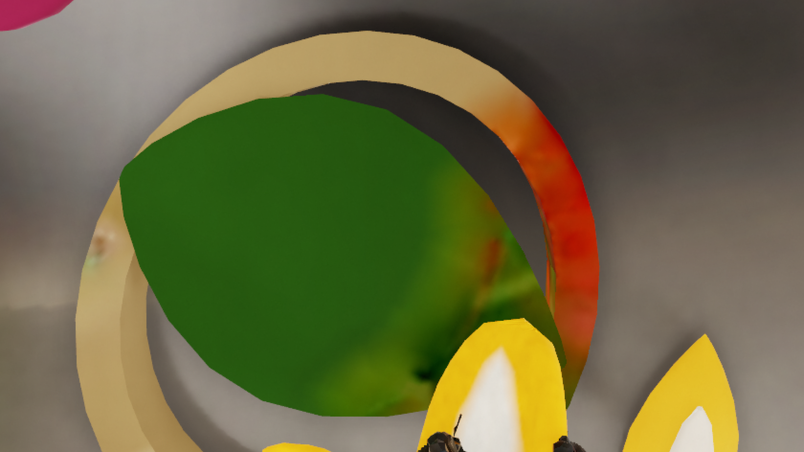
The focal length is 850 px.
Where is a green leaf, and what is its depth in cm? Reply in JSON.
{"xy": [271, 233], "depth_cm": 13.0}
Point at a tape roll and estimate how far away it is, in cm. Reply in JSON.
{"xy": [576, 245], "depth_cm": 13.4}
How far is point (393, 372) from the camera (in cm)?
13.5
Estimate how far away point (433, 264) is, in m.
0.132
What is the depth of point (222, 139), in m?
0.128
